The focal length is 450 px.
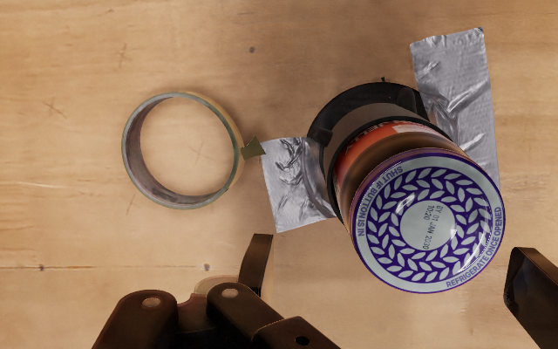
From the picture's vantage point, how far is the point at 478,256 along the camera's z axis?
0.199m

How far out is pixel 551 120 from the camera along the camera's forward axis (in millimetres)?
314

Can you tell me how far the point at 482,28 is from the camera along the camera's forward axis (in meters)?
0.301

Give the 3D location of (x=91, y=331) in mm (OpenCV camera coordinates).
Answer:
(-157, 131, 379)

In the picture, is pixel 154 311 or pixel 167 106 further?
pixel 167 106

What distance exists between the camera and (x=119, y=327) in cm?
10.0

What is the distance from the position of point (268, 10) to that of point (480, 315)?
28.0 centimetres

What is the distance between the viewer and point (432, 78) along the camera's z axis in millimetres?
311

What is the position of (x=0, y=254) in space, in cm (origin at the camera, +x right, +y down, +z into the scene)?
(-22.4, 6.4, 36.5)

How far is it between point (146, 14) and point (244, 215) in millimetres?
158

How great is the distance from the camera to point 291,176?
1.097ft

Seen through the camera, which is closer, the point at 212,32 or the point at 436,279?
the point at 436,279

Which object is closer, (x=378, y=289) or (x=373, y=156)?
(x=373, y=156)

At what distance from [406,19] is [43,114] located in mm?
267

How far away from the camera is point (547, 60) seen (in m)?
0.304

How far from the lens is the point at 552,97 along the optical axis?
31.0 centimetres

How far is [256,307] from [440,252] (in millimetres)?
121
